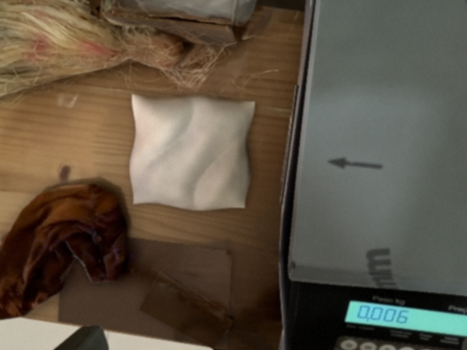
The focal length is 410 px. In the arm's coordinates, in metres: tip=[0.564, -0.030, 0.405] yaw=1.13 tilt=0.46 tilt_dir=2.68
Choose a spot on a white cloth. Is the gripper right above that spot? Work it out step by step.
White cloth: pixel (208, 166)
Spot straight below the gripper: (269, 187)
Gap right in the image ≈ -0.072 m
Gap up in the image ≈ 0.024 m
Image right, in the arm's axes = (cos(yaw), sin(yaw)) = (cos(1.13), sin(1.13)) = (0.427, 0.904)
Image up, in the arm's axes = (-sin(yaw), cos(yaw)) = (-0.904, 0.427)
Move = gap right × image right + gap up × image up = -0.072 × (0.427, 0.904) + 0.024 × (-0.904, 0.427) = (-0.052, -0.055) m
Target = tip + move = (0.564, -0.030) + (-0.052, -0.055) = (0.512, -0.085) m
Distance to move = √((-0.052)² + (-0.055)²) = 0.076 m
Lined up (within 0.02 m)? 0.076 ≥ 0.02, so no
